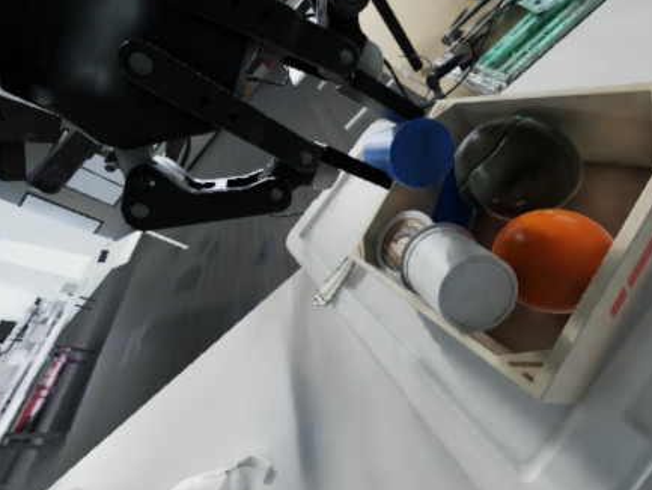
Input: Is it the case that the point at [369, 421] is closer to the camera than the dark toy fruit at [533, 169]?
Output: no
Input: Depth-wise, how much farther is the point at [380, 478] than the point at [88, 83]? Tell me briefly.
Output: 208 mm behind.
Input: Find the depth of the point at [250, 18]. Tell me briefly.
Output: Its depth is about 84 mm.
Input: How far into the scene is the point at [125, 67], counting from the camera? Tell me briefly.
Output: Estimated at 83 mm.
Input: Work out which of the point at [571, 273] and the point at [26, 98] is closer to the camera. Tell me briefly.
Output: It looks like the point at [26, 98] is nearer.
